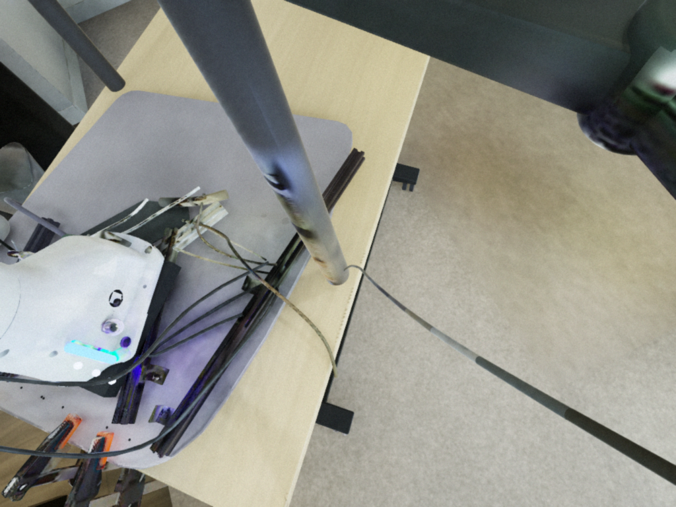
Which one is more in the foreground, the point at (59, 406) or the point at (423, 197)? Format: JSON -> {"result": "point at (59, 406)"}
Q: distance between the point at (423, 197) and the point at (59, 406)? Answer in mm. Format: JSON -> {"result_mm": 1220}
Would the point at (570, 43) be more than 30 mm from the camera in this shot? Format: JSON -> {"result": true}
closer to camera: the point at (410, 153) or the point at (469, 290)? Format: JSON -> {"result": "point at (469, 290)"}
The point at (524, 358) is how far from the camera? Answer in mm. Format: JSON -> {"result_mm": 1098}
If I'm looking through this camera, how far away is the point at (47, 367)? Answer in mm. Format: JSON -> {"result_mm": 403}
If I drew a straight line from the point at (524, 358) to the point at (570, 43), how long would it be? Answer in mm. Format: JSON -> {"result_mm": 1220}
